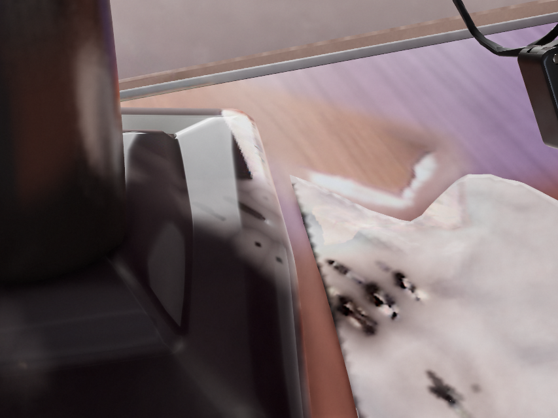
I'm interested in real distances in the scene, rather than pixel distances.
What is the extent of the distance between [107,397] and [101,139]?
0.128 m

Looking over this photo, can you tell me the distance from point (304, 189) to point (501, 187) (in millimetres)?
142

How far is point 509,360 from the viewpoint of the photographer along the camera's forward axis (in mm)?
468

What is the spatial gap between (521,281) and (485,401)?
0.325 ft

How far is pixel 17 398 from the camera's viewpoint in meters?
0.402

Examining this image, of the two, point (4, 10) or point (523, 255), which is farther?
point (523, 255)

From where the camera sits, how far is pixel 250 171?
55.3 centimetres

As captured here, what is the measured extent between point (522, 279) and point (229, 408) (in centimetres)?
21.8

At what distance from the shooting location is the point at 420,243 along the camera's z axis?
1.790 feet

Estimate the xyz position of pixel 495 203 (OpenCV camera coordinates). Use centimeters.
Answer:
(15.2, -0.4, 57.6)

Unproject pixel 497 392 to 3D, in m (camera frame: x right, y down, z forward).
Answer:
(0.120, 0.101, 0.450)

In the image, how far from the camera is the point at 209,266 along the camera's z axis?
47.2 cm

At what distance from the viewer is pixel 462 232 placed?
0.553m

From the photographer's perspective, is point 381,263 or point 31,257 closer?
point 31,257

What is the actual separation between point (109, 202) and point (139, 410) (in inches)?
4.14

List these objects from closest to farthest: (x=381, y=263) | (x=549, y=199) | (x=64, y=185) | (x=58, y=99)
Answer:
(x=58, y=99) → (x=64, y=185) → (x=381, y=263) → (x=549, y=199)

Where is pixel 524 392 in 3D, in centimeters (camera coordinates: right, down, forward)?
(13.4, 10.1, 45.0)

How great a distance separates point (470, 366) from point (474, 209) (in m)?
0.141

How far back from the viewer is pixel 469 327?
48.7 centimetres

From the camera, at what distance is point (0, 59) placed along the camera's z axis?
33.7 cm

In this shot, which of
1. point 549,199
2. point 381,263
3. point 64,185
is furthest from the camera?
point 549,199

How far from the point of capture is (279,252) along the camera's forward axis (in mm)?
494
